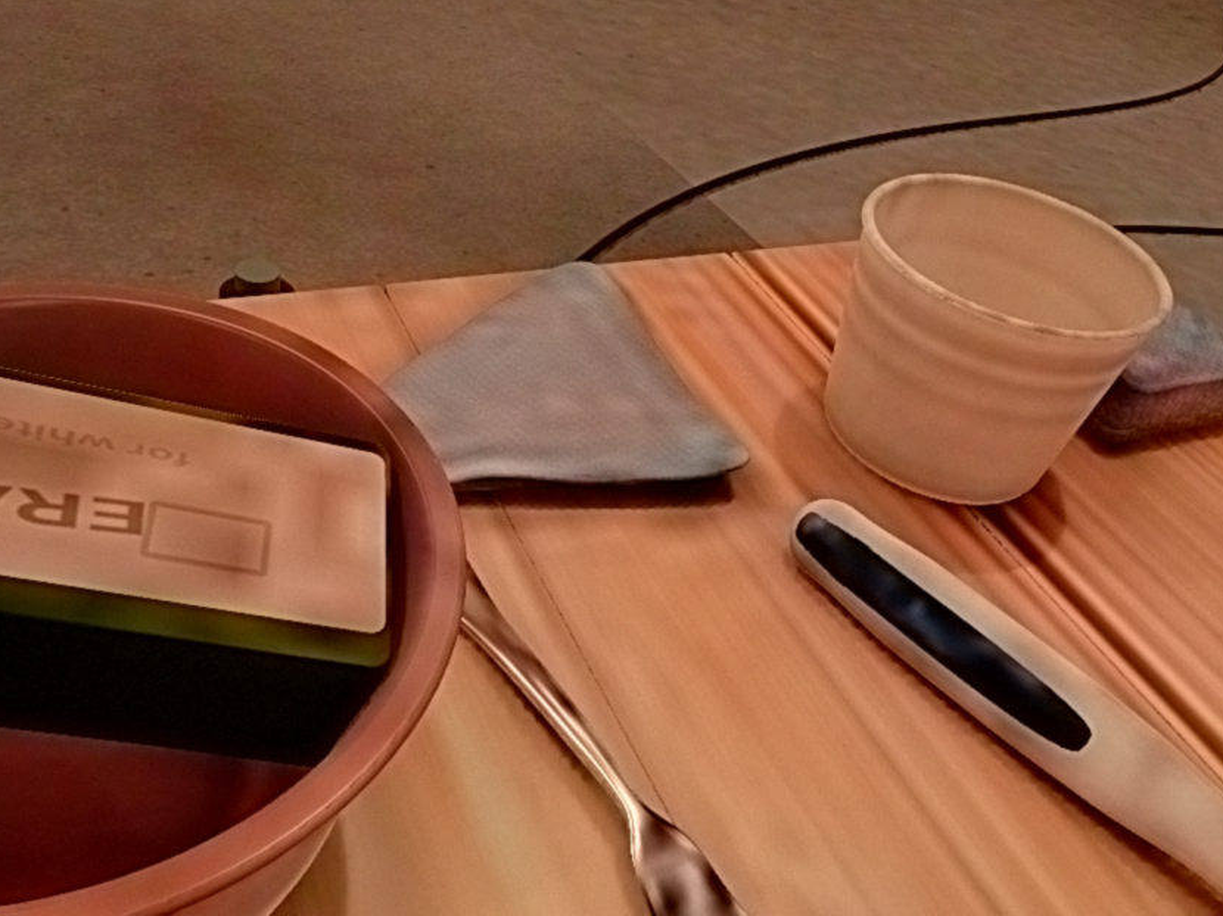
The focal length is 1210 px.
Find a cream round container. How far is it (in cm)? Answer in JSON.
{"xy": [970, 414], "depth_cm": 36.0}
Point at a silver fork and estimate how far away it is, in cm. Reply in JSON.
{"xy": [660, 881], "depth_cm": 26.0}
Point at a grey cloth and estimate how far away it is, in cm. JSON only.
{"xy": [517, 365], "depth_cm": 39.6}
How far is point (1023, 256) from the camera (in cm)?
41.2
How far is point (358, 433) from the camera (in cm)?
25.3
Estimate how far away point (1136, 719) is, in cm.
29.3
